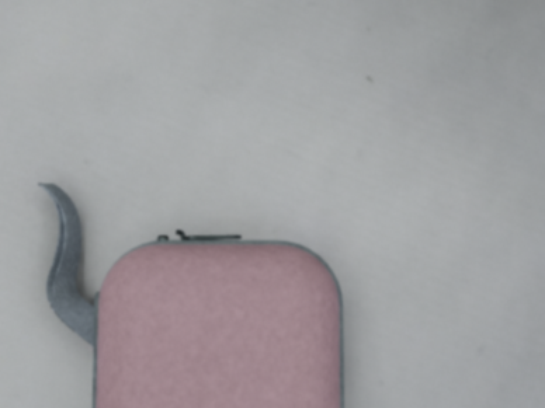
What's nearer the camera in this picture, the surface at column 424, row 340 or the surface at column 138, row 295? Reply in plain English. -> The surface at column 138, row 295, by the look of it.
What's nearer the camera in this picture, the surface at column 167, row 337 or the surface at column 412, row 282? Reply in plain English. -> The surface at column 167, row 337, by the look of it.
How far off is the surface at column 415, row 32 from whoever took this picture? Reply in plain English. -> I'd estimate 0.225 m.
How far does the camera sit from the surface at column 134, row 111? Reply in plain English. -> Around 0.215 m.
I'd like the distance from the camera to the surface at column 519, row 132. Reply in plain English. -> 0.218 m or so.
